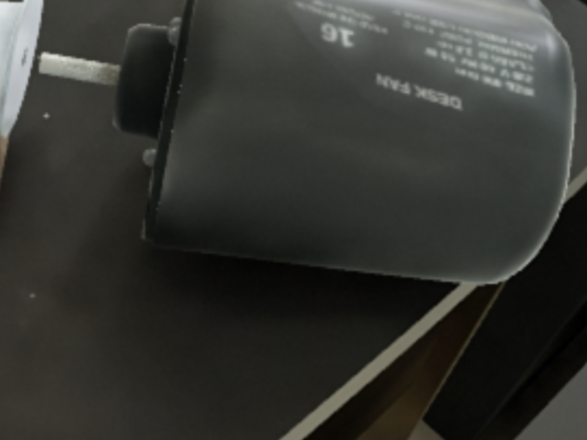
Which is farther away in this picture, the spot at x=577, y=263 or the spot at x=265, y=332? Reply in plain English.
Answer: Of the two, the spot at x=577, y=263 and the spot at x=265, y=332, the farther is the spot at x=577, y=263.
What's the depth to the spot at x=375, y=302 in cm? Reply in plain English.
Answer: The distance between the camera and the spot at x=375, y=302 comes out to 39.3 cm.
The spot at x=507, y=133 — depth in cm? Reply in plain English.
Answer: Relative to the camera, the spot at x=507, y=133 sits at a depth of 33.6 cm.
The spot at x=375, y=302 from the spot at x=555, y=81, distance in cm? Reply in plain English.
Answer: Measured in 3D, the distance from the spot at x=375, y=302 to the spot at x=555, y=81 is 10.8 cm.
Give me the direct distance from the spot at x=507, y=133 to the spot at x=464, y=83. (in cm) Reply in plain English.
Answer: distance from the spot at x=507, y=133 to the spot at x=464, y=83 is roughly 2.2 cm
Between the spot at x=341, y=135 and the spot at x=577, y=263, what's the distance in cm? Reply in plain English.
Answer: The spot at x=341, y=135 and the spot at x=577, y=263 sit about 49.7 cm from each other.
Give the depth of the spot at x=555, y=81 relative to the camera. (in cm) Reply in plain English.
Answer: The distance between the lens and the spot at x=555, y=81 is 34.7 cm.
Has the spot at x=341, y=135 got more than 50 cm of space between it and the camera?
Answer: No.
